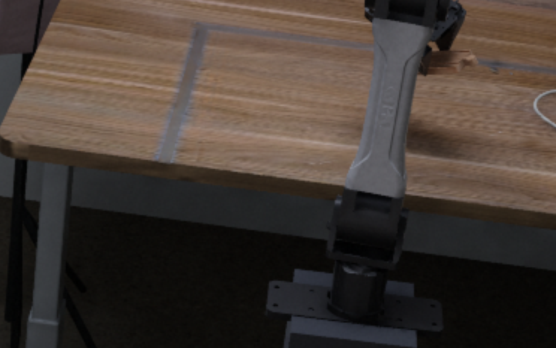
**Question:** Which sits closer to the camera, the surface at column 199, row 15 or the surface at column 162, row 296, in this frame?
**Answer:** The surface at column 199, row 15.

**Question:** Of the surface at column 226, row 150 and the surface at column 159, row 251, which one is farther from the camera?
**Answer:** The surface at column 159, row 251.

**Question:** what depth is the surface at column 87, row 12 at
**Answer:** 2.71 metres.

**Question:** Looking at this photo, what's the depth of the surface at column 329, row 24?
**Answer:** 2.79 metres.

**Question:** Need depth of the surface at column 473, row 114 from the camera.
**Answer:** 2.56 metres.

